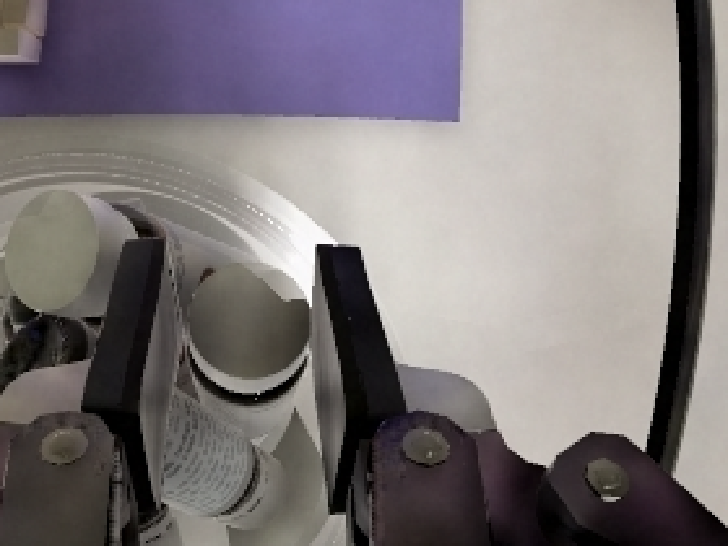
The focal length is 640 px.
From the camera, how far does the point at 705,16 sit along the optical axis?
208 millimetres

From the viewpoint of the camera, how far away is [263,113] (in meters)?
0.170

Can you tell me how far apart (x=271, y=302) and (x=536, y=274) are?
0.119m

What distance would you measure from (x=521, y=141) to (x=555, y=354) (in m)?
0.071

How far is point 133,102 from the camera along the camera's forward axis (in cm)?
16.0

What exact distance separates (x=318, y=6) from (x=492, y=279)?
0.318 ft

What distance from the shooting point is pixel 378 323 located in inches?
3.38

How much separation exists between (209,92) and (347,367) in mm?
113

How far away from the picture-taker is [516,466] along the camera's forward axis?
71 millimetres

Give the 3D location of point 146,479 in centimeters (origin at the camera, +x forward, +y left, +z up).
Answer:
(7.4, 2.6, -2.6)

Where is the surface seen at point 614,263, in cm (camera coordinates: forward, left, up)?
(21.0, -8.6, 0.2)

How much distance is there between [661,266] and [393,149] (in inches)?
4.32

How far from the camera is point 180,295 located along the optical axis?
120 mm

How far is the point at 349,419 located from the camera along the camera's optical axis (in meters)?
0.071

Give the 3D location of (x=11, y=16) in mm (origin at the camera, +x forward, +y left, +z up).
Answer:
(124, 80, 59)

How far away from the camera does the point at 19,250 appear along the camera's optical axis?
98mm

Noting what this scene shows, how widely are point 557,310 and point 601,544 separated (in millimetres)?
155

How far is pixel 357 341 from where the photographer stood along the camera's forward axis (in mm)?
82
